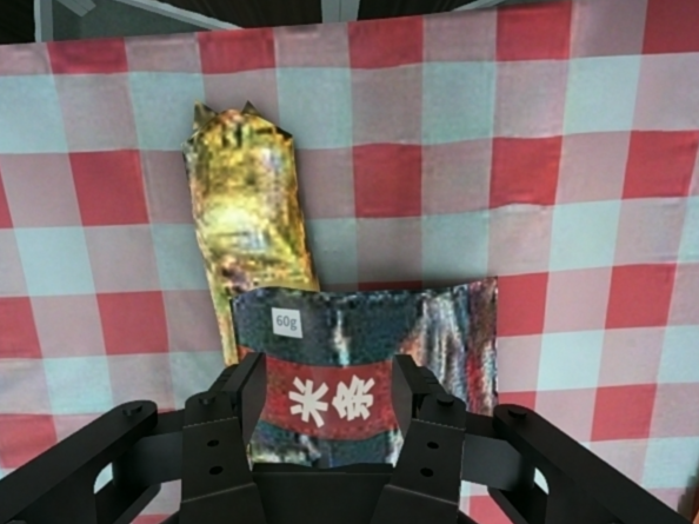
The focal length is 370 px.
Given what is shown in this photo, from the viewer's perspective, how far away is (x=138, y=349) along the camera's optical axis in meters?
0.23

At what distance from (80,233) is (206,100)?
10.8 cm

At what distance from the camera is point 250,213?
0.626 feet

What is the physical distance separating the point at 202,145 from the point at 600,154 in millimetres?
224

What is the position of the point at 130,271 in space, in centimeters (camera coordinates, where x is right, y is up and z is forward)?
(-13.2, -0.6, 21.9)

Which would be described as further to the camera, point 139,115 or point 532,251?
point 532,251

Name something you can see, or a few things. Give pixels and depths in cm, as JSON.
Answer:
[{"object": "gold snack bag", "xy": [232, 170], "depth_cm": 19.1}]

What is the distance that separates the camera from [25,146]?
0.20 meters

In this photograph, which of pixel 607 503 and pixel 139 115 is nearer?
pixel 607 503

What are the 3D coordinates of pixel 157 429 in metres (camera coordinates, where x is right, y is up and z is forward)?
(-0.052, -0.045, 0.098)

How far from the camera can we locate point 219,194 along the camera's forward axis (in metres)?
0.19

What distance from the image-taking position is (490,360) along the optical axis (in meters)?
0.24

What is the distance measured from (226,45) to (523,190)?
18.4 cm

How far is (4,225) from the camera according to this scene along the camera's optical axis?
21.1 centimetres

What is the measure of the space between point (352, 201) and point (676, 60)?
19.4cm

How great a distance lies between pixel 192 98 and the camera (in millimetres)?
203

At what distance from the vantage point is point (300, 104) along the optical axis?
0.21 metres

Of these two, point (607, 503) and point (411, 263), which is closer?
point (607, 503)
